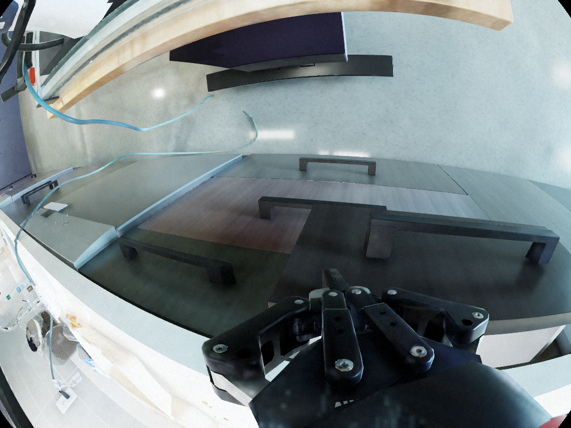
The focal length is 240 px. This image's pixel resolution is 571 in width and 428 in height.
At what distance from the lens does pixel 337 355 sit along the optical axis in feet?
0.214

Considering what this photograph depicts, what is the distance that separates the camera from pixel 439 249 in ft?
0.649

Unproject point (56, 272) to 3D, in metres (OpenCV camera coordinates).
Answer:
(-0.396, 0.102, 0.269)

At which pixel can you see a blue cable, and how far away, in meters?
[76,381], 0.481 meters

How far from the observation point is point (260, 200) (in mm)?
425

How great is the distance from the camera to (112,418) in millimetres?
444

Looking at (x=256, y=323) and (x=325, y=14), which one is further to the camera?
(x=325, y=14)

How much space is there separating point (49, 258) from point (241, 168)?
61.9cm

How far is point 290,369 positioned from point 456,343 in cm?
7.1

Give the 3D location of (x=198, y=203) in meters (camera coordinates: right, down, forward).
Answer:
(-0.200, -0.025, 0.527)

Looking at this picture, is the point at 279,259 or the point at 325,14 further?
the point at 325,14

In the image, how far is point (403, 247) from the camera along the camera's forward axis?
0.683 ft

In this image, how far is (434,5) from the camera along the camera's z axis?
0.099 metres

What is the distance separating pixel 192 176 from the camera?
0.664m

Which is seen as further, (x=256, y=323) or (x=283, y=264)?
(x=283, y=264)

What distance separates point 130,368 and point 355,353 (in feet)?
0.991

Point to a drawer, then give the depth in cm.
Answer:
(325, 164), 75.8 cm

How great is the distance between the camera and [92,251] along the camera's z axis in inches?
13.21

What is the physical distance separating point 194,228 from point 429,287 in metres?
0.385
